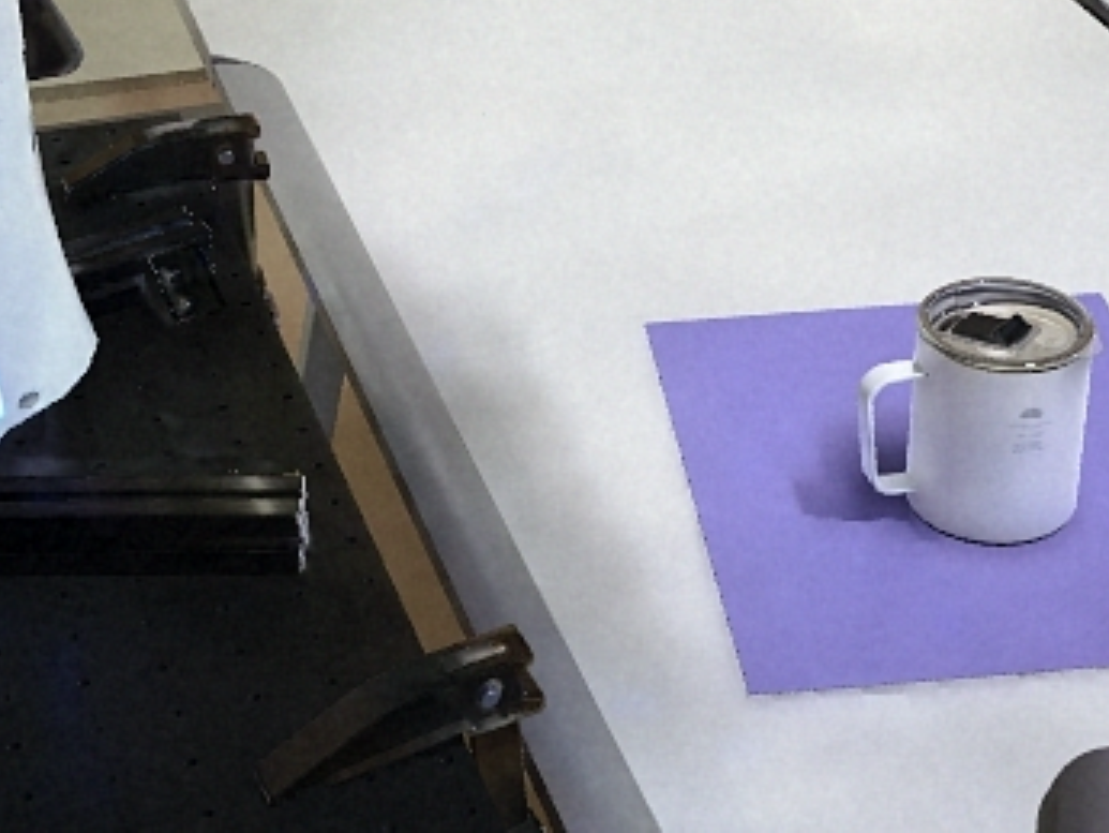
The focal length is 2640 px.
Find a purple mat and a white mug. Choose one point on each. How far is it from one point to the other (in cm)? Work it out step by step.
Purple mat: pixel (811, 506), depth ≈ 129.7 cm
White mug: pixel (982, 445), depth ≈ 124.3 cm
Offset across the image ≈ 8.5 cm
Depth offset = 129.7 - 124.3 = 5.4 cm
Straight-line distance = √(offset across the image² + depth offset²) = √(8.5² + 5.4²) = 10.1 cm
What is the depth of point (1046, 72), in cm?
175.9
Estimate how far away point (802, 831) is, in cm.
109.2
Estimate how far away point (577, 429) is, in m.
1.360
